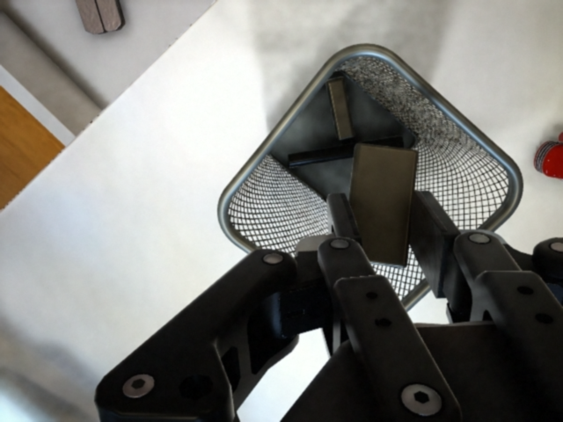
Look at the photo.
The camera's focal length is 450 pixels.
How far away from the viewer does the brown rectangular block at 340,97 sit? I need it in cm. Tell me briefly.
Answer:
The camera is 26.7 cm from the brown rectangular block at 340,97.
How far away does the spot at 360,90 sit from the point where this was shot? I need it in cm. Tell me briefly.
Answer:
Roughly 27.4 cm.
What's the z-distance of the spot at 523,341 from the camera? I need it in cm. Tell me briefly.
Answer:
Close to 8.0 cm.
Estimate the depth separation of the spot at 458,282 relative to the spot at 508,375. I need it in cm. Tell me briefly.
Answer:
4.4 cm, approximately.
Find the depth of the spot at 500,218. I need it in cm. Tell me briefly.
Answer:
Estimated at 18.7 cm.
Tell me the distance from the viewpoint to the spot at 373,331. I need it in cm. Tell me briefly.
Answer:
8.3 cm, roughly.
